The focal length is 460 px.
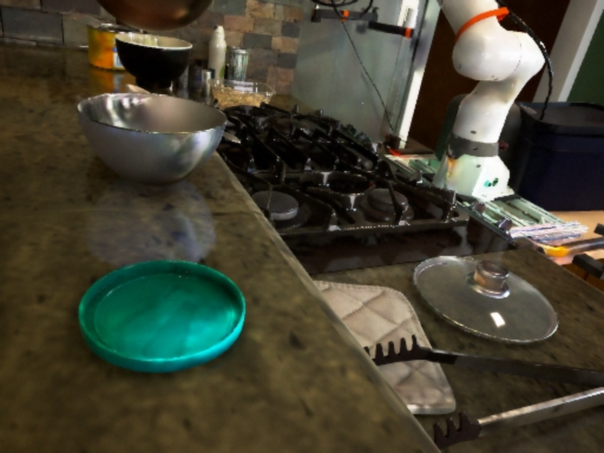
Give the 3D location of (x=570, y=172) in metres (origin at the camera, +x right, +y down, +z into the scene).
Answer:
(0.702, -0.140, 1.205)

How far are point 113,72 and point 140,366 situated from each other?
0.67 metres

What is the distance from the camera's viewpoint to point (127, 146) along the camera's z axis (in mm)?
349

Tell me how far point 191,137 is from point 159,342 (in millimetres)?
177

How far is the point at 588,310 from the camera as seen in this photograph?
65.2 cm

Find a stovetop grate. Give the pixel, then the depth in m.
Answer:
(358,224), 0.719 m

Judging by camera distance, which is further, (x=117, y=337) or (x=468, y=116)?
(x=468, y=116)

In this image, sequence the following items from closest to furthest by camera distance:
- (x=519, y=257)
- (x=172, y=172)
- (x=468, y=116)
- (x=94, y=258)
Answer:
(x=94, y=258), (x=172, y=172), (x=519, y=257), (x=468, y=116)

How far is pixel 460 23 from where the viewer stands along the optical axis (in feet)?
3.54

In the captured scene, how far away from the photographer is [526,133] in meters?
1.21

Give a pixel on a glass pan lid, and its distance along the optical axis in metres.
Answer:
[498,303], 0.589 metres

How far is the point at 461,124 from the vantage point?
3.693 ft

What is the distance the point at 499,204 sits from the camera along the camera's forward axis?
1.25 m

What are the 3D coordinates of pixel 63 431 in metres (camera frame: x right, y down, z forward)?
(-0.098, 0.084, 0.190)

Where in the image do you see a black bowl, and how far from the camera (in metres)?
[152,65], 0.670 metres

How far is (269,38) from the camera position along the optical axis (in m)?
1.54

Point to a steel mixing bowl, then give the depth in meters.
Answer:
(129, 125), 0.439 meters

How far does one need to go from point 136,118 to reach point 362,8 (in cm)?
142.4

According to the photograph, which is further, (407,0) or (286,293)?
(407,0)

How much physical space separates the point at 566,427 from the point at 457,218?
1.342 feet

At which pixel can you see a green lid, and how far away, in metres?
(163, 294), 0.275 metres

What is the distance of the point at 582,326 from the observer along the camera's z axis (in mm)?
615
